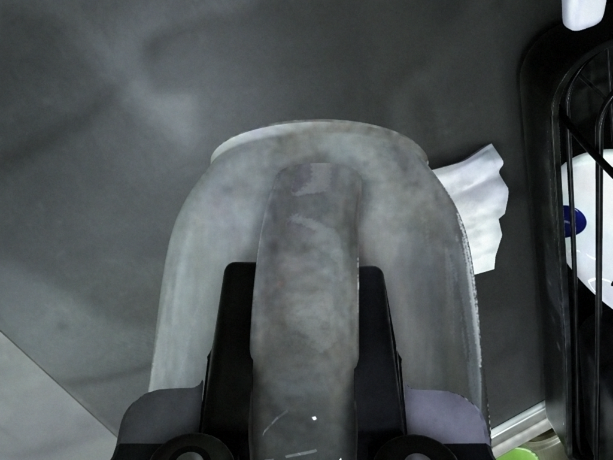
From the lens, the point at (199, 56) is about 34.2 cm away.
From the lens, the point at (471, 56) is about 39.0 cm away.
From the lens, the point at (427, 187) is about 16.8 cm away.
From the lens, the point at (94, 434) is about 169.1 cm away.
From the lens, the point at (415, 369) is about 14.7 cm away.
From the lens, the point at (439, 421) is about 10.7 cm away.
